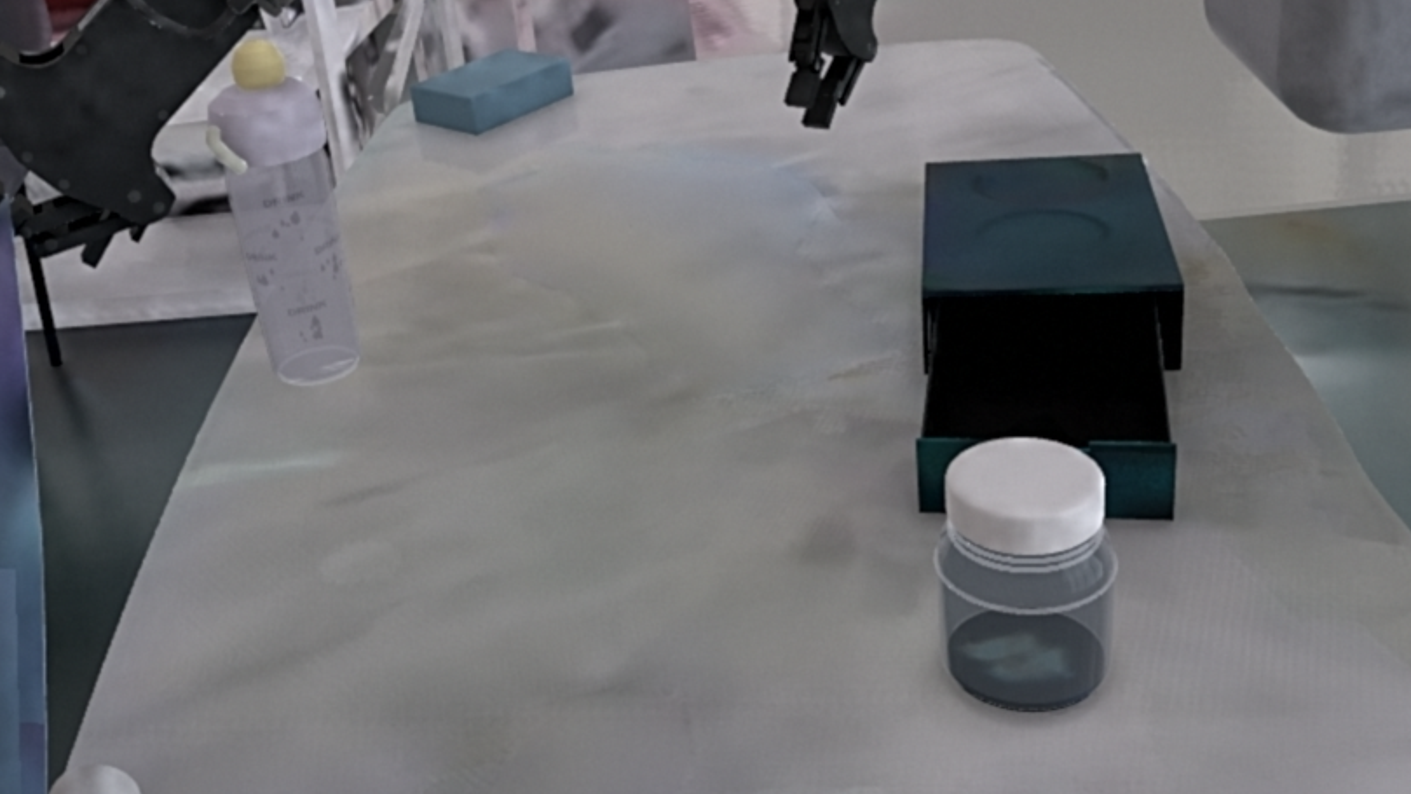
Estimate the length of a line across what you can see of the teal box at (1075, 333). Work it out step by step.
True span: about 16.3 cm
Edges: (922, 329), (1182, 337)
Span in the image = sqrt((1182 - 922)^2 + (337 - 329)^2) = 260 px
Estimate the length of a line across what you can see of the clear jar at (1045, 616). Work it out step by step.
True span: about 7.6 cm
Edges: (938, 612), (1112, 620)
Span in the image = sqrt((1112 - 938)^2 + (620 - 612)^2) = 174 px
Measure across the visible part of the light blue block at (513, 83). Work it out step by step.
True span: about 16.7 cm
Edges: (415, 121), (570, 61)
Span in the image = sqrt((570 - 415)^2 + (121 - 61)^2) = 166 px
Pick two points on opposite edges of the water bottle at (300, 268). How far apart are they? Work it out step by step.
True span: about 6.8 cm
Edges: (248, 278), (346, 260)
Span in the image = sqrt((346 - 248)^2 + (278 - 260)^2) = 100 px
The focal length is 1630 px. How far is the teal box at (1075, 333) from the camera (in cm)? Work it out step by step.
Depth = focal length * true span / span in the image = 1630 * 16.3 / 260 = 102.2 cm
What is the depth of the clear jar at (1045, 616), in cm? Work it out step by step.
Depth = focal length * true span / span in the image = 1630 * 7.6 / 174 = 71.2 cm
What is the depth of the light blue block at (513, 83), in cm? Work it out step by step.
Depth = focal length * true span / span in the image = 1630 * 16.7 / 166 = 164.0 cm
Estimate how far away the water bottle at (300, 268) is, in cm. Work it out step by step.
Depth = focal length * true span / span in the image = 1630 * 6.8 / 100 = 110.8 cm
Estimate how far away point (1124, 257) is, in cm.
100.9
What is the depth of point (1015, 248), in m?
1.042
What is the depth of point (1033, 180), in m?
1.150
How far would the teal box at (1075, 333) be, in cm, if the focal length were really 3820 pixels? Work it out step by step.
Depth = focal length * true span / span in the image = 3820 * 16.3 / 260 = 239.5 cm
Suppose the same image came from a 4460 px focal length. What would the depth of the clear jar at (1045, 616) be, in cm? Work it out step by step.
Depth = focal length * true span / span in the image = 4460 * 7.6 / 174 = 194.8 cm
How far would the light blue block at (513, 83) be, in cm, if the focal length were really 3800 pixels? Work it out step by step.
Depth = focal length * true span / span in the image = 3800 * 16.7 / 166 = 382.3 cm
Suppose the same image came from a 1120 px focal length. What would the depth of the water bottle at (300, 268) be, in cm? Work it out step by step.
Depth = focal length * true span / span in the image = 1120 * 6.8 / 100 = 76.2 cm
